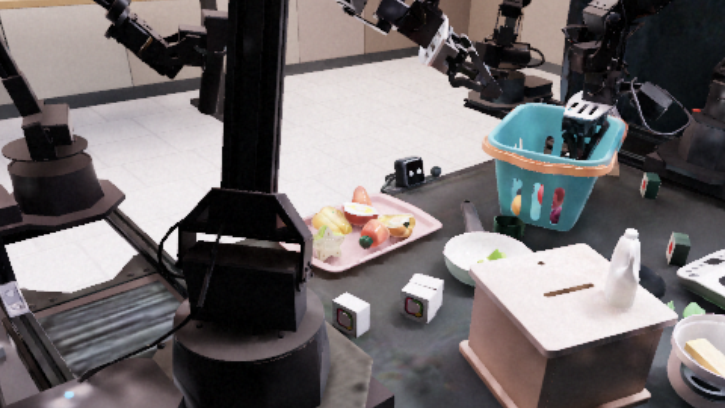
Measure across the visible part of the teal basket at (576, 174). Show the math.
True span ≈ 16.1 cm
Edges: (486, 153), (599, 176)
Span in the image = √((599 − 486)² + (176 − 153)²) = 115 px
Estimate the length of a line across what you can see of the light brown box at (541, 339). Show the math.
True span ≈ 20.2 cm
Edges: (470, 363), (659, 300)
Span in the image = √((659 − 470)² + (363 − 300)²) = 199 px
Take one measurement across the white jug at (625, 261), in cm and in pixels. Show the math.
True span ≈ 7.5 cm
Edges: (616, 308), (633, 229)
Span in the image = √((633 − 616)² + (308 − 229)²) = 81 px
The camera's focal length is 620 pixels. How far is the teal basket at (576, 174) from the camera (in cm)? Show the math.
Distance = focal length × true span ÷ span in the image = 620 × 16.1 ÷ 115 = 86.8 cm
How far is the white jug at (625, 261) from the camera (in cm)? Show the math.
Distance = focal length × true span ÷ span in the image = 620 × 7.5 ÷ 81 = 57.4 cm
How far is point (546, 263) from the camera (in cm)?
64.7
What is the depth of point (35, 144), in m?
0.78
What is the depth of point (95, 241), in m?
2.31
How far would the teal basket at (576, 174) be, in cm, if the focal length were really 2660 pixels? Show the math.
Distance = focal length × true span ÷ span in the image = 2660 × 16.1 ÷ 115 = 372.4 cm
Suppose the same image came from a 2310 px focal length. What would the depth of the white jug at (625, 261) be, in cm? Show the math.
Distance = focal length × true span ÷ span in the image = 2310 × 7.5 ÷ 81 = 213.9 cm
